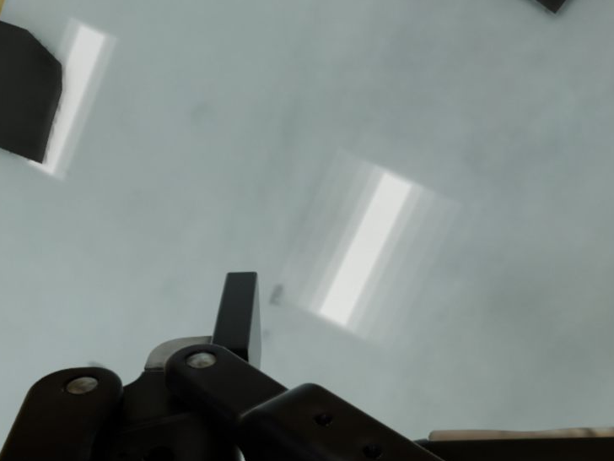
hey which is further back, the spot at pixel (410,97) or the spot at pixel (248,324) spot at pixel (410,97)
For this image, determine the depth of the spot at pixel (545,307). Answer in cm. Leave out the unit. 24
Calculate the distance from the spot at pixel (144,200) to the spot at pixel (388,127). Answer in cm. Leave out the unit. 10
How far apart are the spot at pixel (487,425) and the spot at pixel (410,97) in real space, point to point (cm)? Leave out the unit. 13
